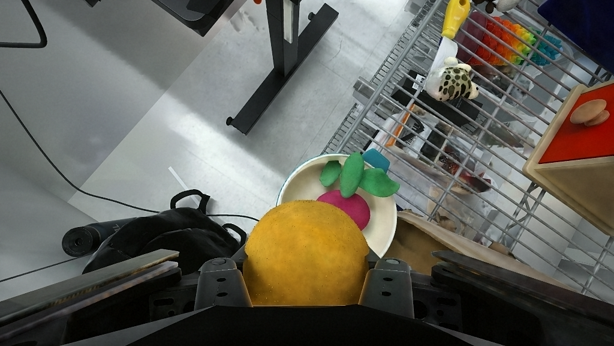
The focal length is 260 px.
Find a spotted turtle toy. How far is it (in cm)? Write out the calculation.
Position in the image: (457, 77)
Endpoints: (449, 56), (452, 98)
Span in the image = √((452 − 449)² + (98 − 56)²) = 42 px
True span ≈ 5.3 cm
Distance from the camera = focal length × true span ÷ span in the image = 260 × 5.3 ÷ 42 = 32.8 cm
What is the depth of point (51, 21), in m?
1.032
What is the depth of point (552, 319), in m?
0.058
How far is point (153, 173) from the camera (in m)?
1.017
